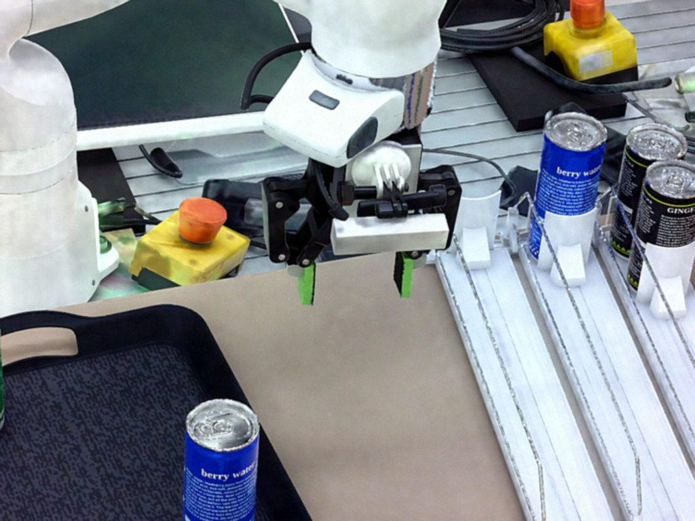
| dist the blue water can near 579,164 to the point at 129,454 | 0.45m. |
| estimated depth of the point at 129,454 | 1.74m. |
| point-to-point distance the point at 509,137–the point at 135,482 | 0.77m. |
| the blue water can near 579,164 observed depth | 1.86m. |
